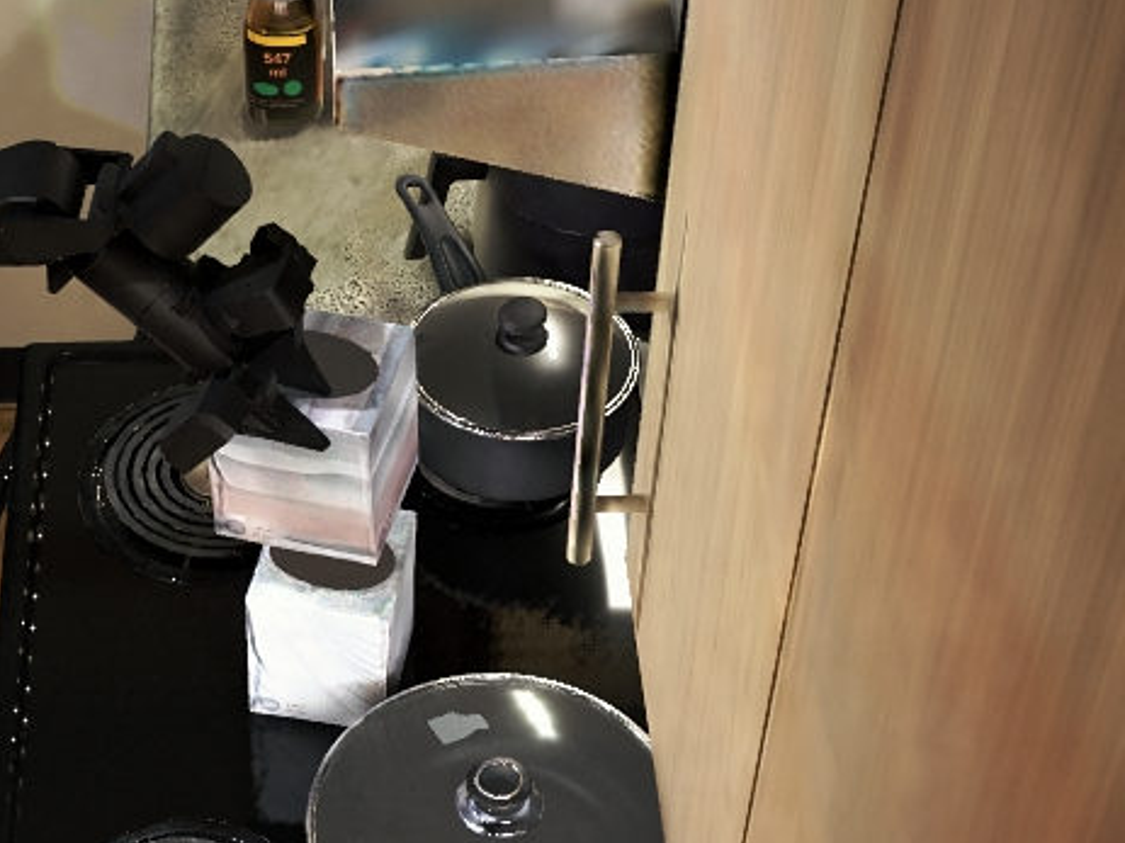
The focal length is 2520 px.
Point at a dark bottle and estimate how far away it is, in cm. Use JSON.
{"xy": [268, 59], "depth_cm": 243.9}
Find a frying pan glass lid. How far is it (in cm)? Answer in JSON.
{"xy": [487, 832], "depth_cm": 171.5}
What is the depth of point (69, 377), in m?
2.178
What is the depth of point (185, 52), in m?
2.591
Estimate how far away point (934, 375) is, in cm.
65.7
